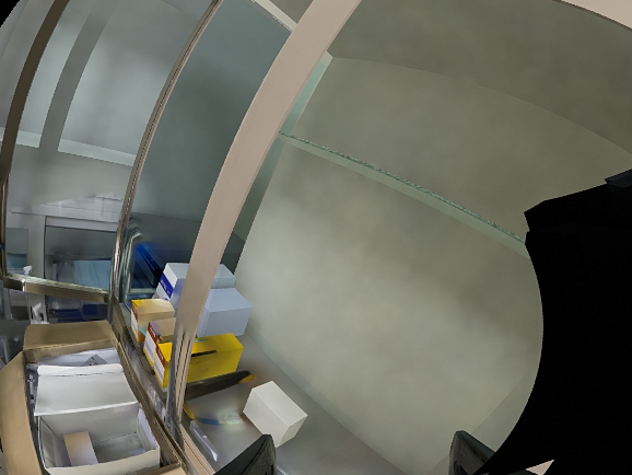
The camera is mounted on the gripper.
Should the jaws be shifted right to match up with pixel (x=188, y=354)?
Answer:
No.
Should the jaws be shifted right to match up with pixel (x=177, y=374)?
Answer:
No.
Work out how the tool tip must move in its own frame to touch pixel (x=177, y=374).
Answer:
Left 276 mm, down 167 mm, forward 252 mm.
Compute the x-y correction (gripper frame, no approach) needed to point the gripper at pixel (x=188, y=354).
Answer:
Left 231 mm, down 112 mm.
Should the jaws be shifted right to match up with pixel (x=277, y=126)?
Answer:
No.
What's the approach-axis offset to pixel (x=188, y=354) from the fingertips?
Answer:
~235 mm.
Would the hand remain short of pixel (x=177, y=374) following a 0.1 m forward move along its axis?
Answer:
Yes.
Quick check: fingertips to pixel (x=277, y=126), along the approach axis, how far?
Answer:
~211 mm.
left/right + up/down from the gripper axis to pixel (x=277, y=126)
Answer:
Left 79 mm, up 169 mm.
